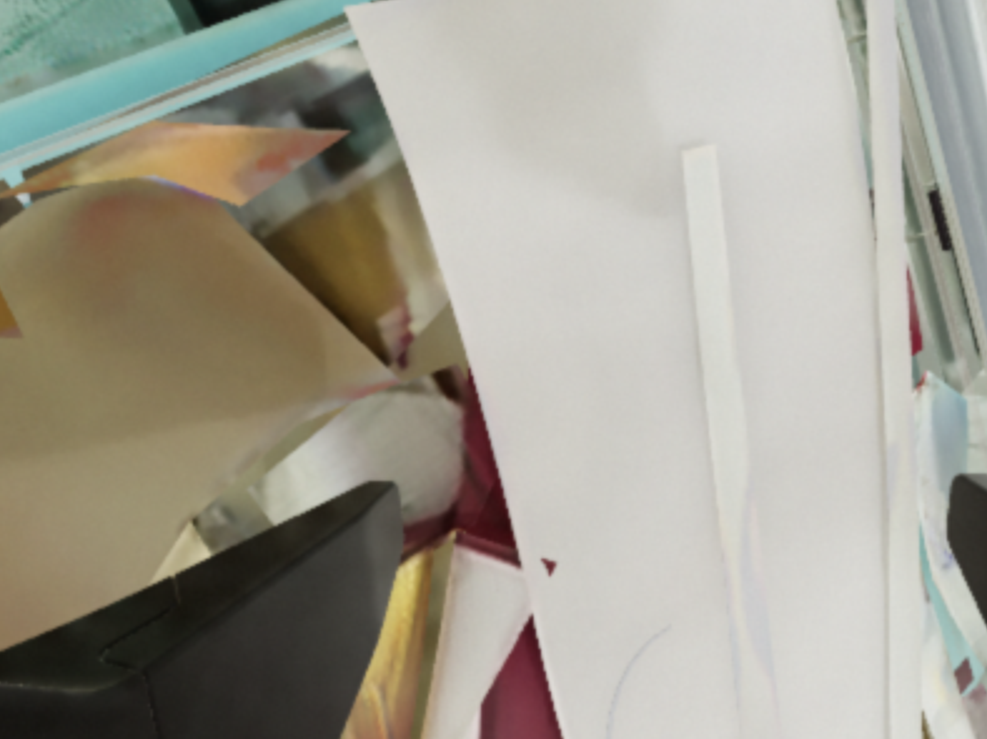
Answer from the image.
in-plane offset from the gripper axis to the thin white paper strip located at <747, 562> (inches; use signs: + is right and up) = 0.9, -1.7
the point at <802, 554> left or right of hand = right
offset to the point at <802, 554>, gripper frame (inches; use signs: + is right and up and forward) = 1.5, -1.9, 2.6
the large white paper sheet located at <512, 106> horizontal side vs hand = left
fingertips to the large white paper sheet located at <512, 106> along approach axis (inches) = 1.6
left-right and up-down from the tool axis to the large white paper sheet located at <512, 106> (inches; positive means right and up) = -1.0, 2.2
